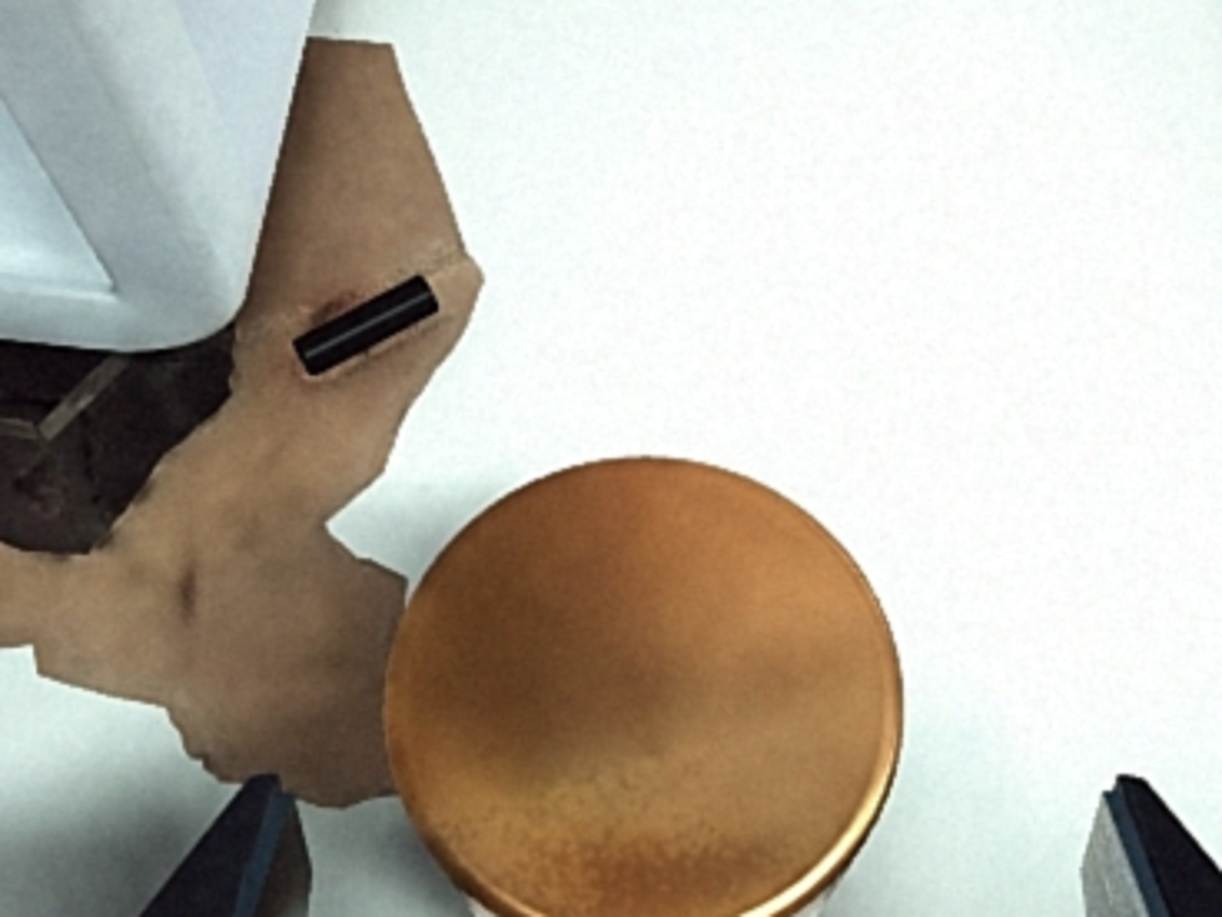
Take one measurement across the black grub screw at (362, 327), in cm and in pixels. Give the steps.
Actual span ≈ 1.6 cm
Opposite edges: (299, 361), (431, 291)
Span in pixels = √((431 − 299)² + (361 − 291)²) = 149 px
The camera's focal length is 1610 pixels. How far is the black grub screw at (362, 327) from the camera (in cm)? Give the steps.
Depth = focal length × actual span ÷ span in pixels = 1610 × 1.6 ÷ 149 = 17.3 cm
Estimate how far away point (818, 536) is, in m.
0.11
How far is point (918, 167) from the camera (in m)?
0.19
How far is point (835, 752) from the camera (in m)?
0.10
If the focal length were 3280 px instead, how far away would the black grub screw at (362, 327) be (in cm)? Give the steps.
Depth = focal length × actual span ÷ span in pixels = 3280 × 1.6 ÷ 149 = 35.2 cm
